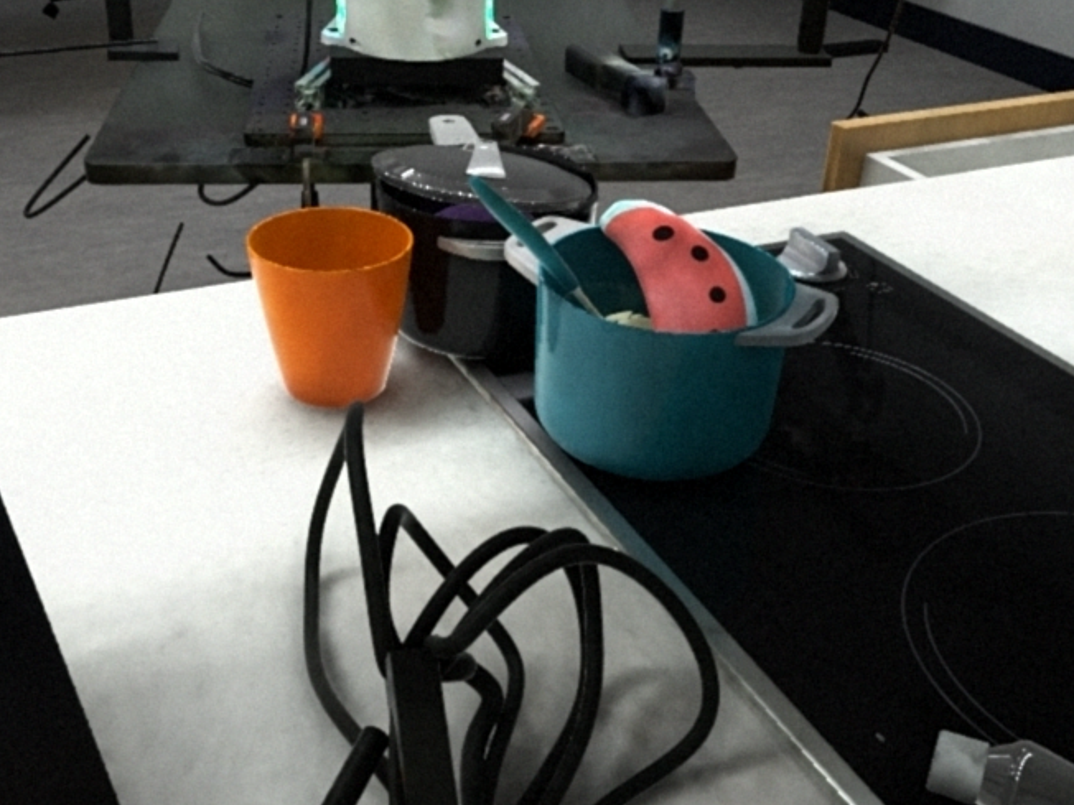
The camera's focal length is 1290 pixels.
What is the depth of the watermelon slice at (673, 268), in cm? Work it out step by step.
Real size ≈ 4.0 cm
Edge pixels: (640, 286), (718, 246)
Size in the image = √((718 − 640)² + (286 − 246)²) = 88 px
Depth = focal length × real size / size in the image = 1290 × 4.0 / 88 = 58.6 cm
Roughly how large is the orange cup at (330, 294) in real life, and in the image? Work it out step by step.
Real size ≈ 10.1 cm
Edge pixels: (330, 207), (330, 408)
Size in the image = 408 − 207 = 201 px
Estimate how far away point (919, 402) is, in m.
0.64
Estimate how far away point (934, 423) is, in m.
0.62
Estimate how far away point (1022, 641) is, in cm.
48.5
